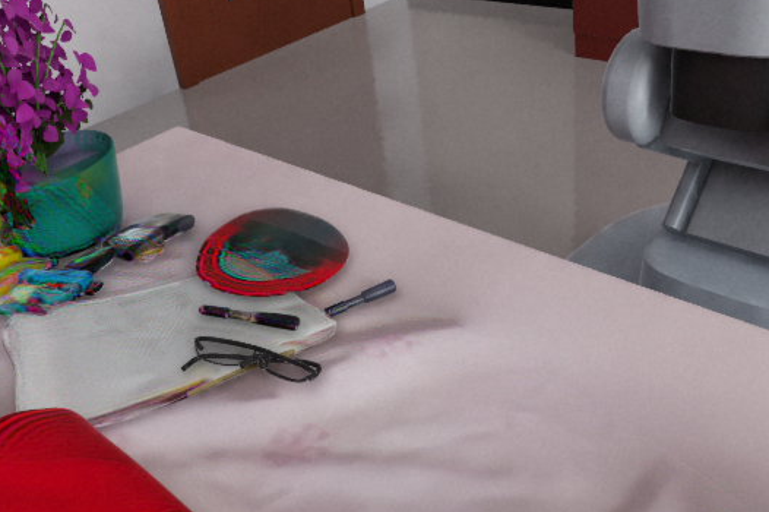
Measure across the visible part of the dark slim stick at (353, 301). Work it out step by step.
True span ≈ 7.6 cm
Endpoints: (326, 313), (394, 284)
Apparent span = √((394 - 326)² + (313 - 284)²) = 74 px
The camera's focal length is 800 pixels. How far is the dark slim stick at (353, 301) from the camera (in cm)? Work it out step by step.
Distance from the camera = focal length · true span / apparent span = 800 · 7.6 / 74 = 82.2 cm
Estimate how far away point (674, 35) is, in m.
0.813
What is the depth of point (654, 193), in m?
1.859
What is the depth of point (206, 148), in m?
1.213
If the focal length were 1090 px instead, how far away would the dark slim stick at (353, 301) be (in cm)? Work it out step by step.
Distance from the camera = focal length · true span / apparent span = 1090 · 7.6 / 74 = 111.9 cm
